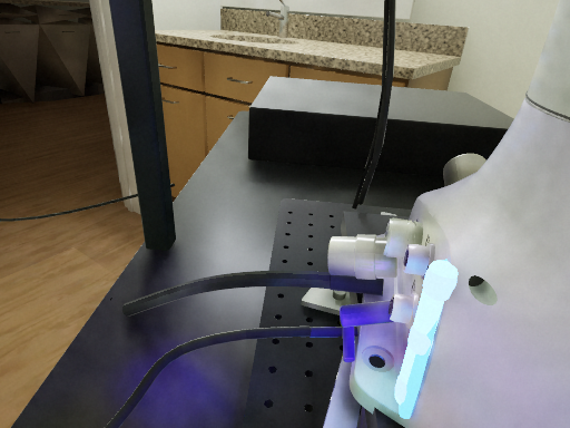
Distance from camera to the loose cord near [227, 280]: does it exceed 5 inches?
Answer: Yes.
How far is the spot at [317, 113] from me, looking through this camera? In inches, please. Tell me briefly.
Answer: 23.3 inches from the camera.
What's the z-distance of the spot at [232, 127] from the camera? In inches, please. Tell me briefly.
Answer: Roughly 31.6 inches.
